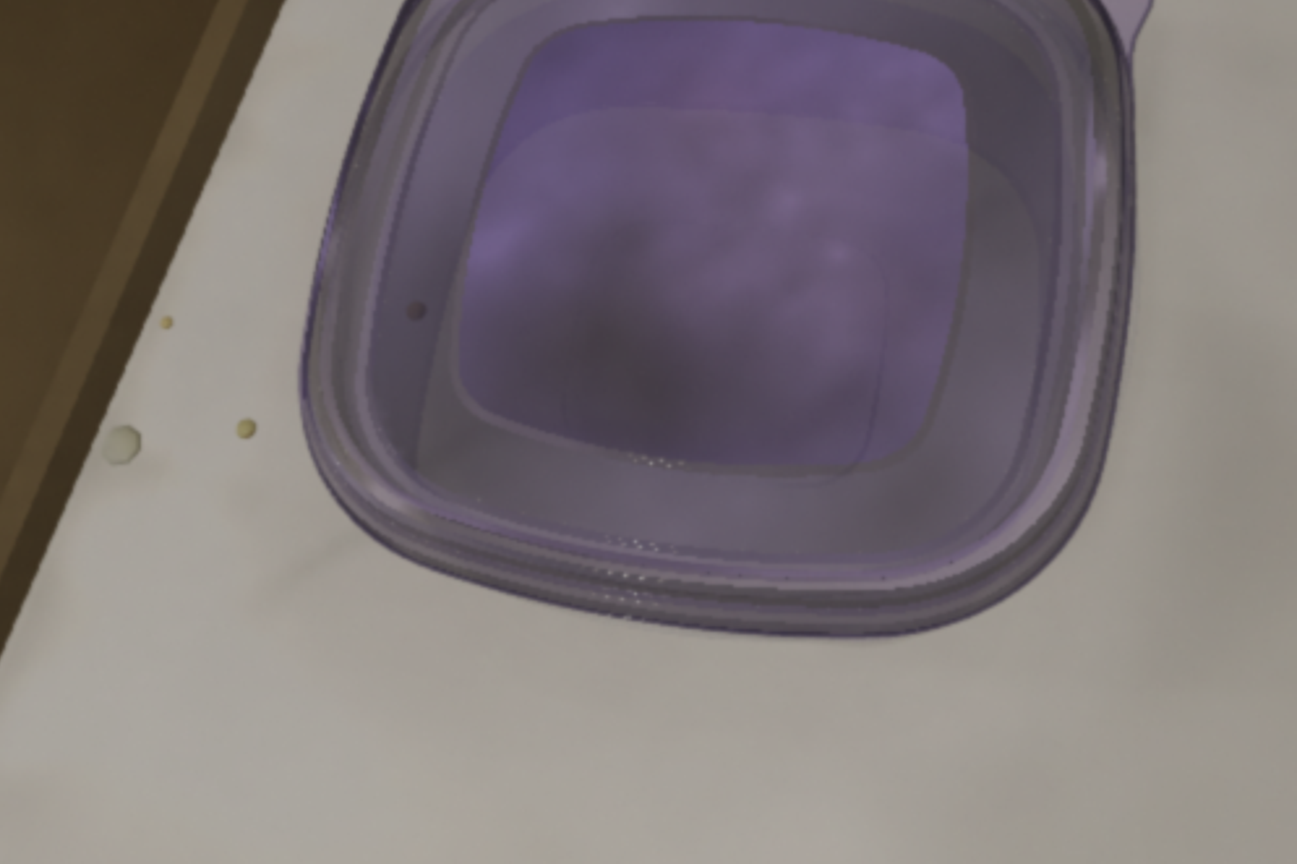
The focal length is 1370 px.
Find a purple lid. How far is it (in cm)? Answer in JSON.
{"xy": [606, 212], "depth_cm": 29.3}
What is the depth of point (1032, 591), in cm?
31.5
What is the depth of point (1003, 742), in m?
0.304
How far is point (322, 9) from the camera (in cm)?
40.2
